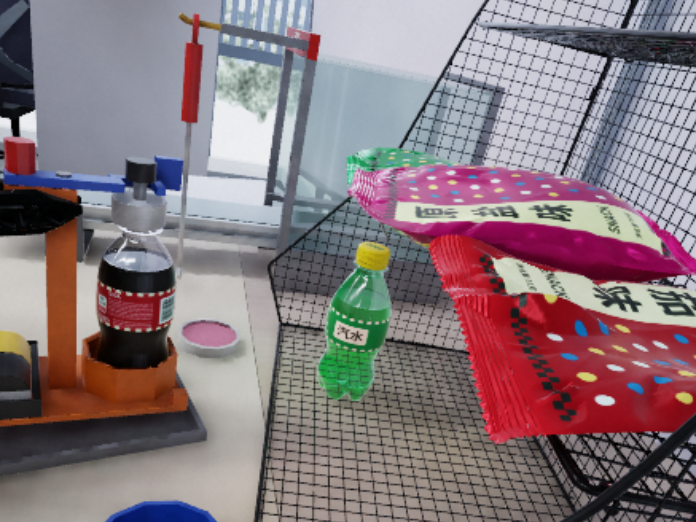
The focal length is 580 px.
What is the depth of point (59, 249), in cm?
41.0
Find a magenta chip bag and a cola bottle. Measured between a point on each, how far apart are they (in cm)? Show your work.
Magenta chip bag: at (555, 233), depth ≈ 30.8 cm
Cola bottle: at (132, 301), depth ≈ 43.1 cm
Difference in the image plane ≈ 27.0 cm
Depth difference = 43.1 - 30.8 = 12.3 cm
Straight-line distance = sqrt(difference in the image plane^2 + depth difference^2) = sqrt(27.0^2 + 12.3^2) = 29.7 cm
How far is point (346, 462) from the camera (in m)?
0.497
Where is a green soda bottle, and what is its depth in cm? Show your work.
Pixel: (360, 336)
Edge pixels: (338, 399), (370, 269)
Size in pixels = sqrt((370 - 338)^2 + (399 - 269)^2) = 134 px
Actual size ≈ 13.3 cm
Distance = focal length * actual size / size in pixels = 580 * 13.3 / 134 = 57.6 cm
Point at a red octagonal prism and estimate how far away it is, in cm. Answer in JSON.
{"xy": [21, 159], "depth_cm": 37.3}
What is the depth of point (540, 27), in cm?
38.9
